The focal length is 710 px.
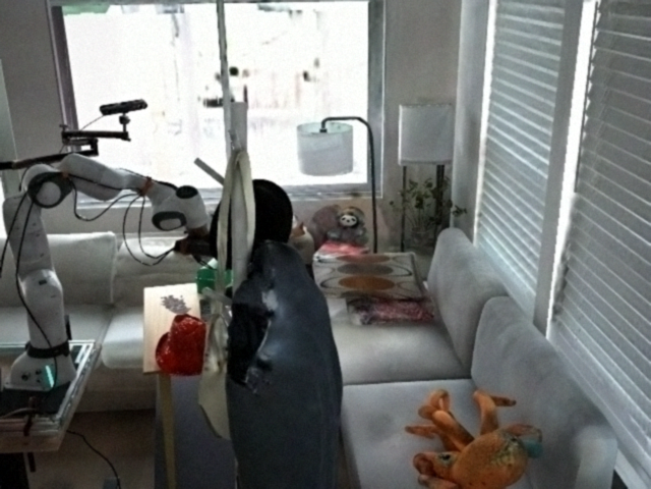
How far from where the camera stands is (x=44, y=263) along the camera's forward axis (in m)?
2.224

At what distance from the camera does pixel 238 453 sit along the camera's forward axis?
173.2 centimetres

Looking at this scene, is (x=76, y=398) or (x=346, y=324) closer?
(x=76, y=398)

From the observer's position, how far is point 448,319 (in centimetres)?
331.3

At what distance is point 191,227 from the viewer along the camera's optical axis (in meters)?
2.359

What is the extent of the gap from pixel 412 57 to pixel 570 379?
2187 millimetres

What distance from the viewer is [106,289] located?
369.1 centimetres

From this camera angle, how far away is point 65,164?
211.9 cm

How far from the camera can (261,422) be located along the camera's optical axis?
5.508 ft

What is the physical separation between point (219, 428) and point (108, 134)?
127.7 centimetres

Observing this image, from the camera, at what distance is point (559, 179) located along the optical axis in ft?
8.522

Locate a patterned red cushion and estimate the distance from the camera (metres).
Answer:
(403, 307), 3.412 metres

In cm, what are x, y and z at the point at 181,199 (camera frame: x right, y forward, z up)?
(-46.3, 227.7, 14.6)

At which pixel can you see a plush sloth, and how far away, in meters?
(343, 234), 3.969 meters

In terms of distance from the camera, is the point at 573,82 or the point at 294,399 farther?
the point at 573,82

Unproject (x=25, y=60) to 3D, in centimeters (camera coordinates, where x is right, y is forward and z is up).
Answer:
(-158.3, 374.0, 97.0)

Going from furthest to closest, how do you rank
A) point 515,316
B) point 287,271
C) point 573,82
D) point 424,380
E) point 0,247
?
point 0,247, point 424,380, point 515,316, point 573,82, point 287,271

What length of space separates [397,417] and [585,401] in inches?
30.11

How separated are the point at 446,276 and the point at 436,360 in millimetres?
490

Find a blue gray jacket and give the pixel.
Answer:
[282, 420]
